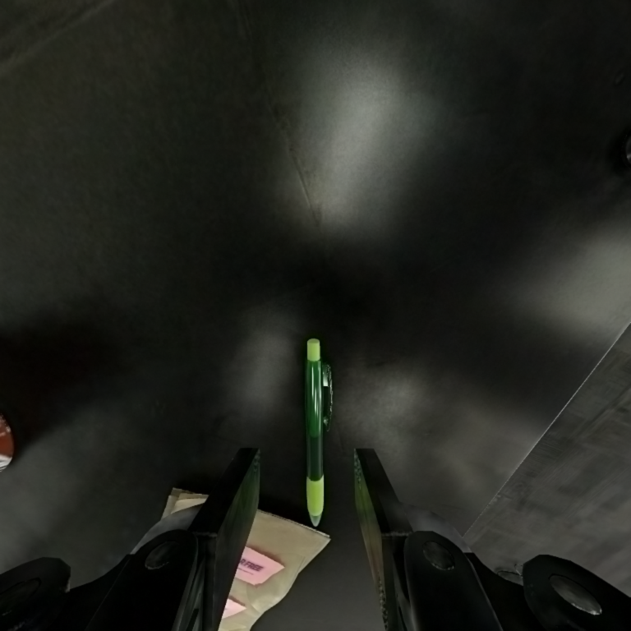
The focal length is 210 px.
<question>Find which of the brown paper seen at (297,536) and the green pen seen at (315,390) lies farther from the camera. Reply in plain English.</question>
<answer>The farther one is the brown paper.</answer>
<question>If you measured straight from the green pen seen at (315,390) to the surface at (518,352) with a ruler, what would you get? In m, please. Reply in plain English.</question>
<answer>Just about 0.109 metres.</answer>
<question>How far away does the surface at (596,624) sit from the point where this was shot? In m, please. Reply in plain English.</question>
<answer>Around 0.029 metres.</answer>
